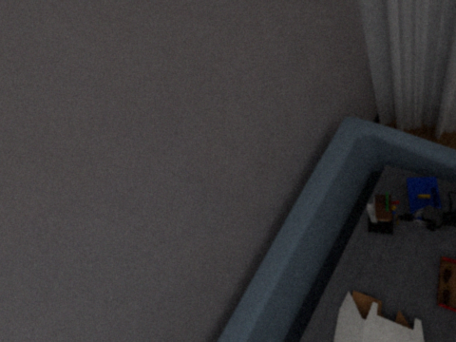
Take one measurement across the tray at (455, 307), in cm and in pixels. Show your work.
True span ≈ 17.5 cm
Edges: (448, 309), (453, 259)
Apparent span = √((453 - 448)² + (309 - 259)²) = 50 px
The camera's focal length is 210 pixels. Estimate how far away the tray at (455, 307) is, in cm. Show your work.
Depth = focal length × true span / apparent span = 210 × 17.5 / 50 = 73.5 cm
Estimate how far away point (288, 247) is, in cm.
95.1
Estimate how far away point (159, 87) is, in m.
0.532
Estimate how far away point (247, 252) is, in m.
1.061
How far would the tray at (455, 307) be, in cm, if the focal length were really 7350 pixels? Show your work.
Depth = focal length × true span / apparent span = 7350 × 17.5 / 50 = 2572.5 cm
